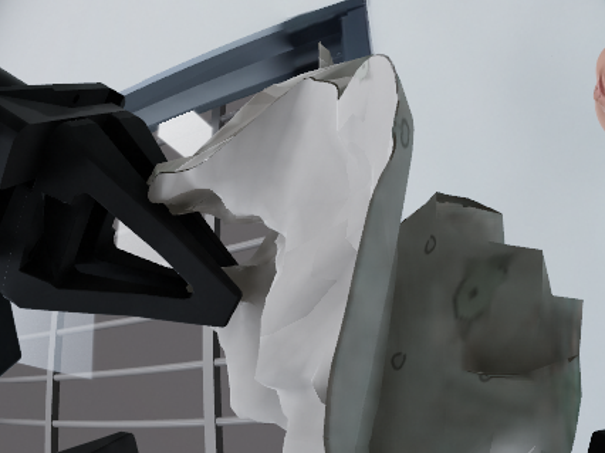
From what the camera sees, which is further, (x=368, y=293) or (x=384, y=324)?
(x=384, y=324)

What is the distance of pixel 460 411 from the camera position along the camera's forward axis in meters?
0.14

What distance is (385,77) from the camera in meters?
0.11

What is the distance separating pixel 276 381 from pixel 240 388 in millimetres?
52

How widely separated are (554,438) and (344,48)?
0.81 m

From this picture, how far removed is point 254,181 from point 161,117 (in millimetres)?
967

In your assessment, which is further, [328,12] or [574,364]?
[328,12]

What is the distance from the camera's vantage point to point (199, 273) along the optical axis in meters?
0.16

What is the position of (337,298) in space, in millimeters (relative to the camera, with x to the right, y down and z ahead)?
(8, 17, 120)

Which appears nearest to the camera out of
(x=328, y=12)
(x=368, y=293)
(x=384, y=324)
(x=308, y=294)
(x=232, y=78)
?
(x=368, y=293)

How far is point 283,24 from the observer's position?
91.2 centimetres

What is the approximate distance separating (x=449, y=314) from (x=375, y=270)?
0.332ft

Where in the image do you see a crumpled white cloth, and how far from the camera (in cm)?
(409,369), 14.9 cm

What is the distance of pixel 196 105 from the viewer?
1011mm

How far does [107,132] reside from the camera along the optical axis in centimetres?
17.5

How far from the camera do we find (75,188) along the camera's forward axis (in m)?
0.15

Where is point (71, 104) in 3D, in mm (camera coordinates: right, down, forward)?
(-91, -47, 185)

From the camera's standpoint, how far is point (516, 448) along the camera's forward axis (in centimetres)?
13.0
